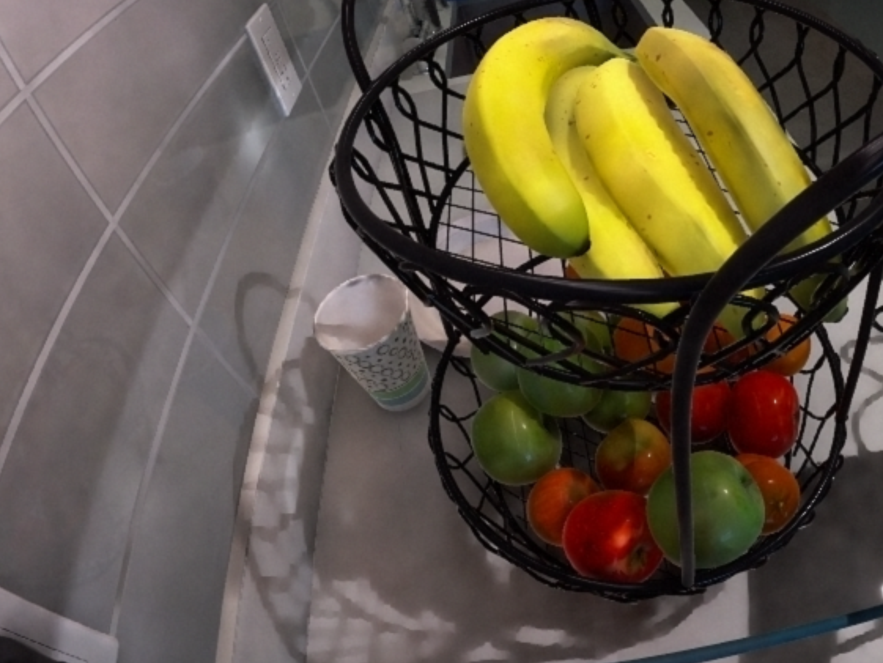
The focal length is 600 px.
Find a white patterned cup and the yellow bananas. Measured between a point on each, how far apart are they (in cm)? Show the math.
White patterned cup: at (373, 312), depth: about 55.1 cm
Yellow bananas: at (628, 175), depth: about 23.2 cm
Difference in the image plane: about 18.2 cm
Depth difference = 55.1 - 23.2 = 31.9 cm
Straight-line distance = sqrt(difference in the image plane^2 + depth difference^2) = sqrt(18.2^2 + 31.9^2) = 36.7 cm
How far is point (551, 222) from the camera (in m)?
0.22
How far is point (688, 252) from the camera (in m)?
0.22
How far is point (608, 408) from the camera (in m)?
0.45
